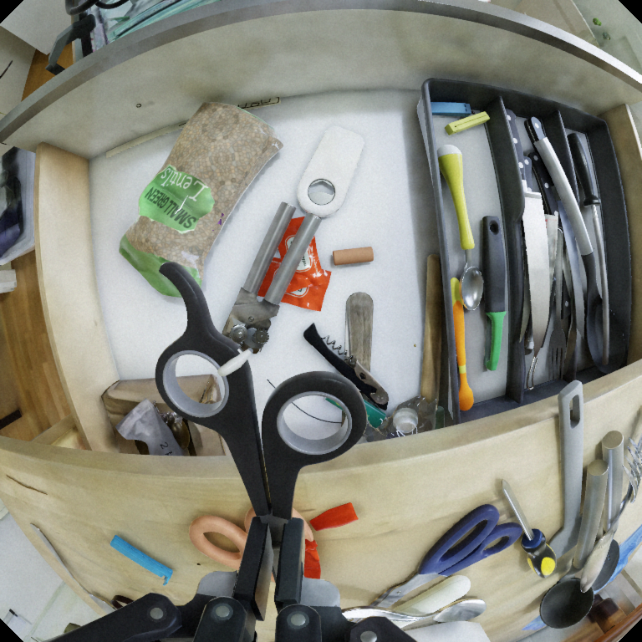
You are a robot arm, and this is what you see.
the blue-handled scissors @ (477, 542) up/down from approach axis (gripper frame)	down by 9.3cm
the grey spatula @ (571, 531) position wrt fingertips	right by 26.4cm, down by 13.9cm, forward by 4.7cm
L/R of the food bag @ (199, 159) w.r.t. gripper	left
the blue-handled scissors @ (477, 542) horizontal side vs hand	right
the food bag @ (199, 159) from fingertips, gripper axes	left by 9.9cm, up by 20.1cm, forward by 19.0cm
